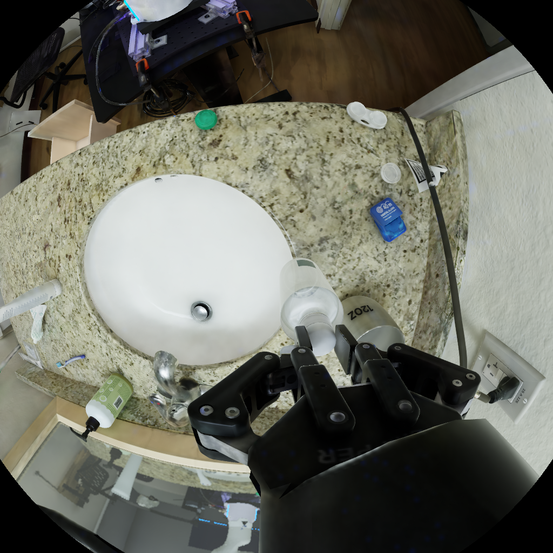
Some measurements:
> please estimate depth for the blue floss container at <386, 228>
approx. 29.7 cm
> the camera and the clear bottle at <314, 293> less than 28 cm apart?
yes
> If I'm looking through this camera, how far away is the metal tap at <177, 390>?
approx. 31.9 cm
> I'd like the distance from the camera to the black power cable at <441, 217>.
approx. 19.6 cm
